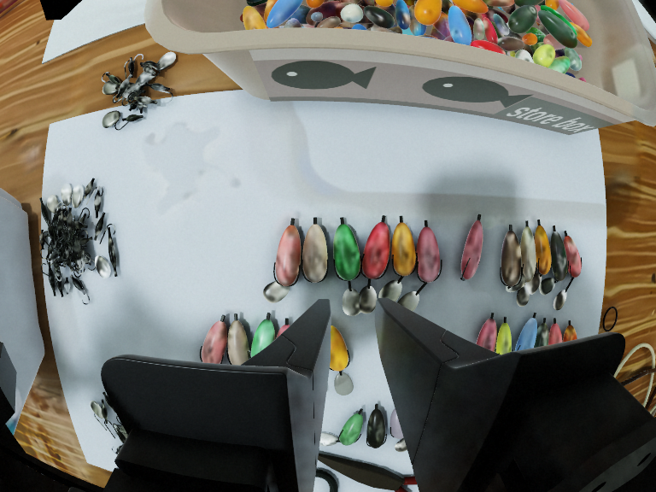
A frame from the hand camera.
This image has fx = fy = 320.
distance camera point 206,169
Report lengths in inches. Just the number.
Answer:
7.4
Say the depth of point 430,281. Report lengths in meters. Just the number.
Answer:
0.189
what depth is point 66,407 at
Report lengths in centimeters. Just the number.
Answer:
19.3
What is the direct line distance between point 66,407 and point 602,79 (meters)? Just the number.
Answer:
0.525
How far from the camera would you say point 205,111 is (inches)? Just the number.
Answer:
7.3
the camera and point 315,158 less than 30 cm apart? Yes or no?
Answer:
yes
